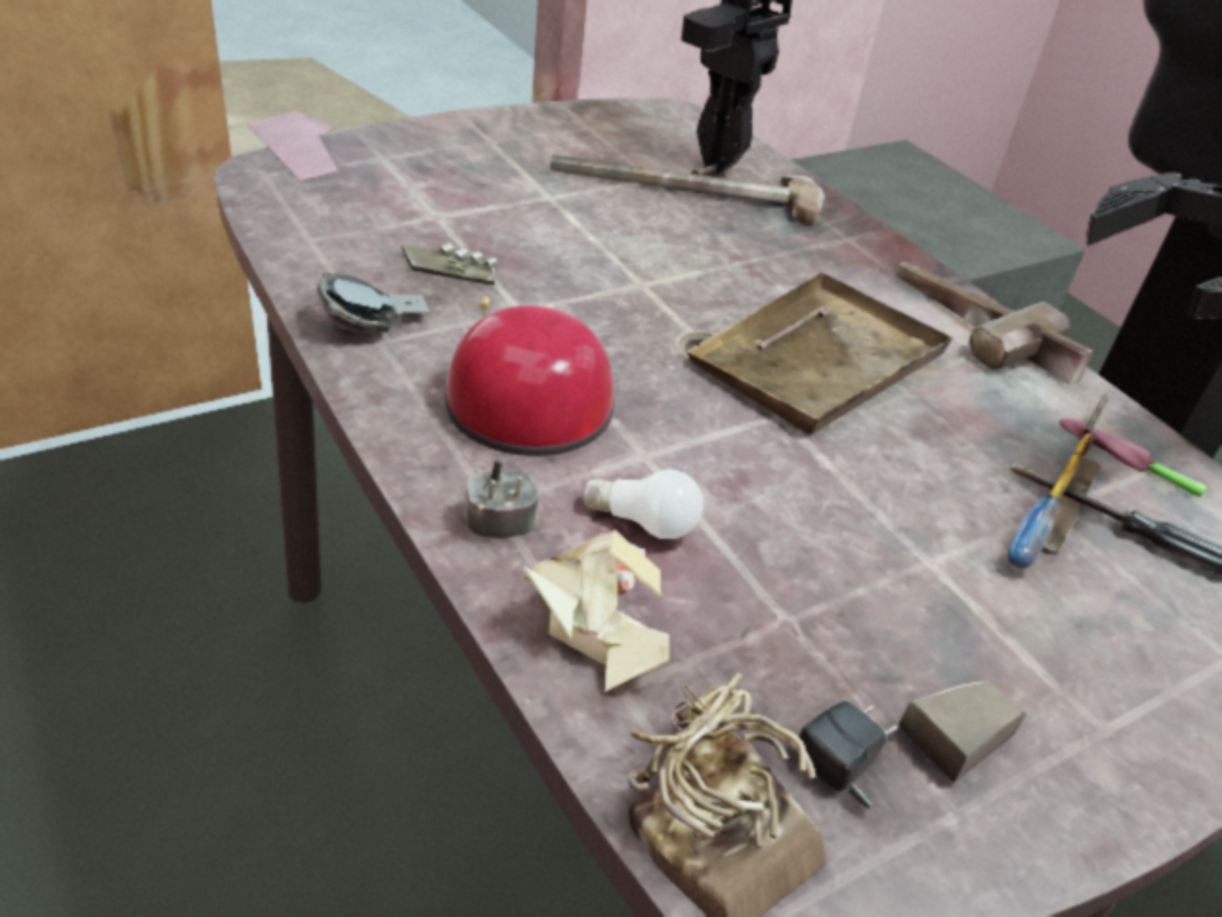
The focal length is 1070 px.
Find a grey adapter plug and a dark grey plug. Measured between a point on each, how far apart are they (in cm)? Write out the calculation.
Grey adapter plug: pixel (499, 514), depth ≈ 85.6 cm
Dark grey plug: pixel (844, 728), depth ≈ 73.2 cm
Offset in the image plane ≈ 28.5 cm
Depth offset = 85.6 - 73.2 = 12.4 cm
Straight-line distance = √(offset in the image plane² + depth offset²) = √(28.5² + 12.4²) = 31.1 cm
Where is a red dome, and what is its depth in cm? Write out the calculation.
Pixel: (512, 405)
Opposite edges: (446, 381), (612, 381)
Span in pixels = 612 - 446 = 166 px
Physical span ≈ 15.1 cm
Distance from the camera = focal length × physical span / span in pixels = 1070 × 15.1 / 166 = 97.3 cm
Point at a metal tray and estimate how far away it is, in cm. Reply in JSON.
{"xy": [812, 358], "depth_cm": 111.7}
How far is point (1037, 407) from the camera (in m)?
1.101
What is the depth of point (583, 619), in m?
0.786
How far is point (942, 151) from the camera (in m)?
2.789
